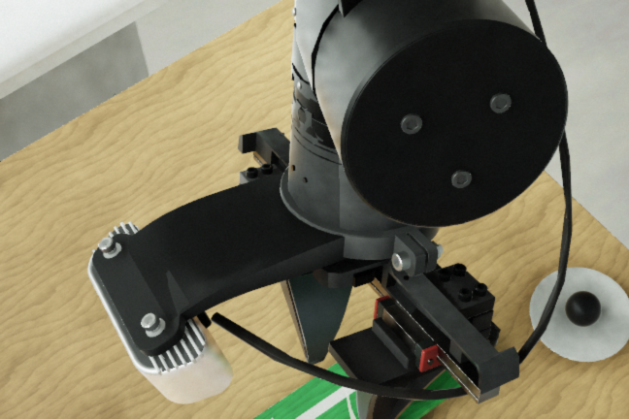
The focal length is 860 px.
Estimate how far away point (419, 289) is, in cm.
31.1
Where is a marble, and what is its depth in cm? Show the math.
Location: (586, 310)
Edges: (564, 308), (601, 308)
Span in pixels = 601 - 564 = 37 px
Real span: about 1.8 cm
Depth = focal length * real span / span in pixels = 860 * 1.8 / 37 = 41.8 cm
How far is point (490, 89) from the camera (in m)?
0.22
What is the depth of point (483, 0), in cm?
21.9
